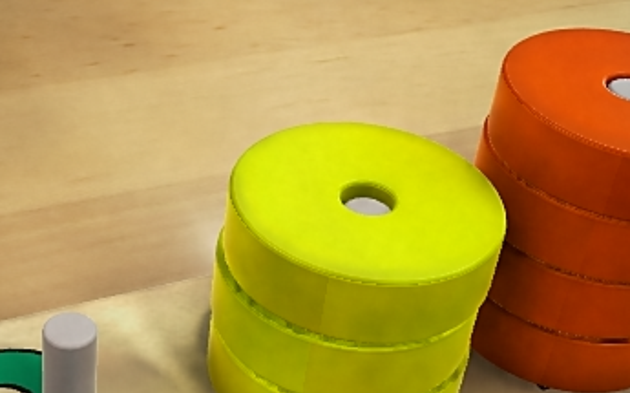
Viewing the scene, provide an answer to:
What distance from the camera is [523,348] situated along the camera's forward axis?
6.86 inches

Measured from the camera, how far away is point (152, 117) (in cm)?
24.6

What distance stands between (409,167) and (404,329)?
0.026 m

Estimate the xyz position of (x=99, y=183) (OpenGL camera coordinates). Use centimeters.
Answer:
(-4.1, 0.2, -22.4)

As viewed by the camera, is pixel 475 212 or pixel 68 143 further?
pixel 68 143

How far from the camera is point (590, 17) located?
0.314 meters

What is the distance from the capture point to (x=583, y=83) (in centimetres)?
16.7

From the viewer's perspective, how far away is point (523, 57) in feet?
0.562

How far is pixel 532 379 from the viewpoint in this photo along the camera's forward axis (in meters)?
0.176

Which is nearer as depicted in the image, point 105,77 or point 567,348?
point 567,348

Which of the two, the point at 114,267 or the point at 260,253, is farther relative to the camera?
the point at 114,267

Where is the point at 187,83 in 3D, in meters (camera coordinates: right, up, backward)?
(-0.028, 0.025, -0.260)

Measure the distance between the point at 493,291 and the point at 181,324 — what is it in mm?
47

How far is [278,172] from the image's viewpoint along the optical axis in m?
0.158

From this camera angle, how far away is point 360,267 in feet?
0.470

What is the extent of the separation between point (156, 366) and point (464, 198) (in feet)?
0.165
